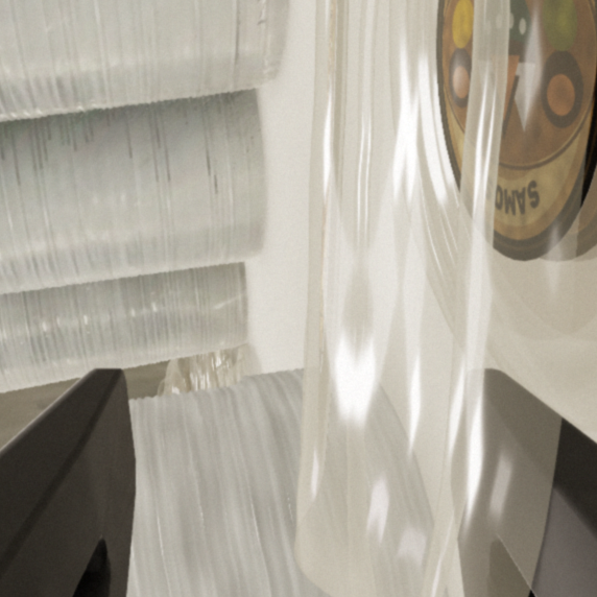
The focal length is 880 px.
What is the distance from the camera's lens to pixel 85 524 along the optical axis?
62 millimetres

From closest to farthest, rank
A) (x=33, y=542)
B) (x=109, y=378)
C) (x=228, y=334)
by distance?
(x=33, y=542) < (x=109, y=378) < (x=228, y=334)

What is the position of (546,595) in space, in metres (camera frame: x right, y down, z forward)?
(0.016, 0.019, 0.059)

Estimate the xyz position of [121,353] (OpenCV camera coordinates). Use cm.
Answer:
(-13.6, 4.2, 67.1)

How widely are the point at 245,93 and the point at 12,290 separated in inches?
7.52

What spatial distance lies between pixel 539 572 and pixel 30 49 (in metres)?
0.37

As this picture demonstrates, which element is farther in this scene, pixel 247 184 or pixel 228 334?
pixel 228 334

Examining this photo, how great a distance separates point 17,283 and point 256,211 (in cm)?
15.3

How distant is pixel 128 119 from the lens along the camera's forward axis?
0.49 metres

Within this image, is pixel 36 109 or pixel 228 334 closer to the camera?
pixel 36 109

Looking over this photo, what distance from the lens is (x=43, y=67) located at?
15.45 inches

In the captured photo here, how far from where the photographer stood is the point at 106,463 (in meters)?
0.07

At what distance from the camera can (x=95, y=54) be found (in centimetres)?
39.2

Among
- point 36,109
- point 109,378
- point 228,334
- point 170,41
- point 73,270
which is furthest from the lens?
point 228,334

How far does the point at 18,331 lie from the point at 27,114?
0.25 metres

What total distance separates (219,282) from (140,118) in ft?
0.59

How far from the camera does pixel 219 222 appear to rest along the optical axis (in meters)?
0.52

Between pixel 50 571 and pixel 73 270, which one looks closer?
pixel 50 571

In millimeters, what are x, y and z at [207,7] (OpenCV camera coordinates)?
(-40, -128, 386)

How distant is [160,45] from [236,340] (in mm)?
331

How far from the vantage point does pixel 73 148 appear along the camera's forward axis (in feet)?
1.60

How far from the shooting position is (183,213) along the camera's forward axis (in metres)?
0.51

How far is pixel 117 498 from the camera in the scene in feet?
0.25
